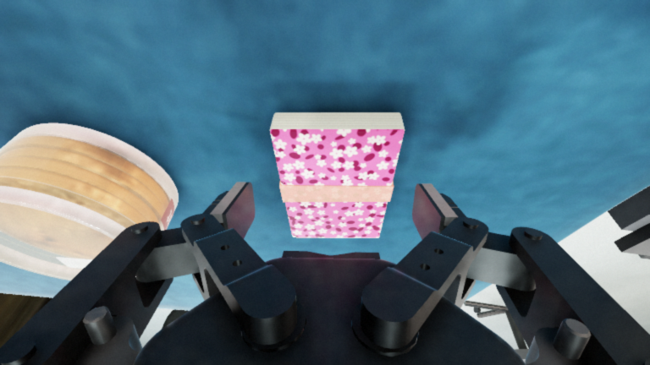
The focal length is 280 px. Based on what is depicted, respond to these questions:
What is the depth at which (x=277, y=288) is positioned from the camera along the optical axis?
64mm

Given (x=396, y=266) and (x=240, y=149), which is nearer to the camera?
(x=396, y=266)

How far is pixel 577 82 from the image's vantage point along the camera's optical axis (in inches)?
4.61

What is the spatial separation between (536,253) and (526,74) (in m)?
0.074

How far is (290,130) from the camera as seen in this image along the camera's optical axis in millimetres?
124

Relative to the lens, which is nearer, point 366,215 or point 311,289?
point 311,289

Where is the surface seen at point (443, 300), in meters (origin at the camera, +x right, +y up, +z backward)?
(0.030, -0.030, -0.072)

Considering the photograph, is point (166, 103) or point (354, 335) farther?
point (166, 103)

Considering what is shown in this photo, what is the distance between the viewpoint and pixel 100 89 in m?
0.128

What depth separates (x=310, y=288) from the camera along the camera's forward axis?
7.5 centimetres

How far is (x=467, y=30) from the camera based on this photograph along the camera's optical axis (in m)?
0.104

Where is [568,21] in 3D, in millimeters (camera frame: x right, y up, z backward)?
(87, 57, -100)

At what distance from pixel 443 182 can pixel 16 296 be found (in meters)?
0.843

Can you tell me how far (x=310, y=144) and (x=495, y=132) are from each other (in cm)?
9.1

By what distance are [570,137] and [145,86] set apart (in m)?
0.202

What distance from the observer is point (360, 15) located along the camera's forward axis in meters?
0.101

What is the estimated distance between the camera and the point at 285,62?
115 millimetres

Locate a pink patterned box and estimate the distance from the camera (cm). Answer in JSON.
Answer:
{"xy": [312, 149], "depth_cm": 13.1}
